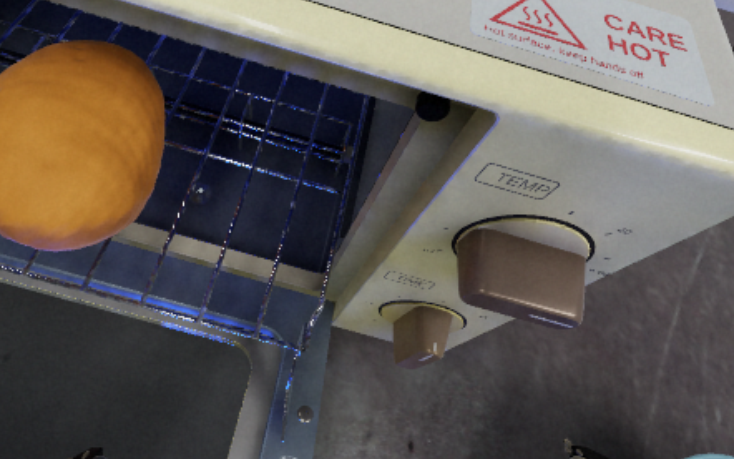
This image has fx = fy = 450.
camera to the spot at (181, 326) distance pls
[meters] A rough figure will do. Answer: Estimated at 0.20 m.
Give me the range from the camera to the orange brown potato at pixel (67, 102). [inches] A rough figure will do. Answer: About 5 in from the camera.
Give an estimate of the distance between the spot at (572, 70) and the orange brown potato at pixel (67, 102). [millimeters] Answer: roughly 146 mm
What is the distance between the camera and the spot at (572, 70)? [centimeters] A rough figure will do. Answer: Approximately 10 cm.
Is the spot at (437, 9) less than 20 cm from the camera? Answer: yes
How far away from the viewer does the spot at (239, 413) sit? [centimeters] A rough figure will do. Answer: I'd say 18 cm.
